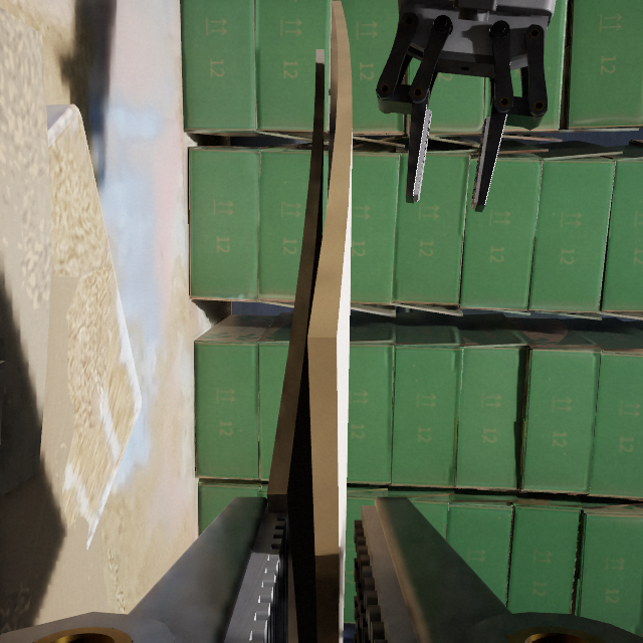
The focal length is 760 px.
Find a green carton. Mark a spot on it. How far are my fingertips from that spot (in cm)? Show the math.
Where the fingertips would meet: pixel (320, 588), depth ≈ 10.4 cm
Green carton: pixel (211, 253), depth ≈ 97.1 cm
Ahead = object depth − fingertip depth = 97.1 − 10.4 = 86.7 cm
Right of the fingertips ≈ -14.0 cm
Down from the fingertips ≈ -12.3 cm
Distance = √(ahead² + right² + down²) = √(86.7² + (-14.0)² + (-12.3)²) = 88.7 cm
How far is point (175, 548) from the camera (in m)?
0.963
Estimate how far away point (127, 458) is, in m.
0.757
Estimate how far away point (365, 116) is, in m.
0.917
